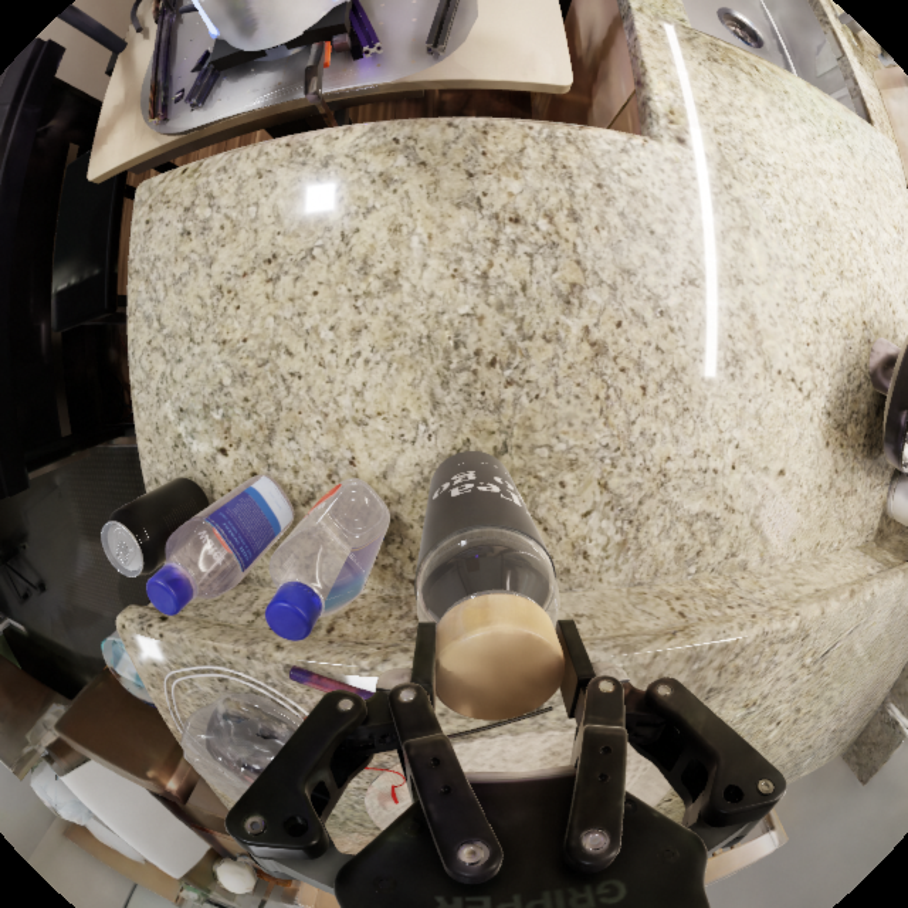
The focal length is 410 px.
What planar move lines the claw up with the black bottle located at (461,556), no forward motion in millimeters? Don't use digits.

Left thirteen millimetres, then up twenty-eight millimetres.

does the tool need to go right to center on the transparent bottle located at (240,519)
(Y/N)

N.

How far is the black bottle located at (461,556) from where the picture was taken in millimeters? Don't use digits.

One hundred sixty-seven millimetres.

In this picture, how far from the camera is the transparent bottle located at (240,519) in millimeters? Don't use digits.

Two hundred eighty-nine millimetres.

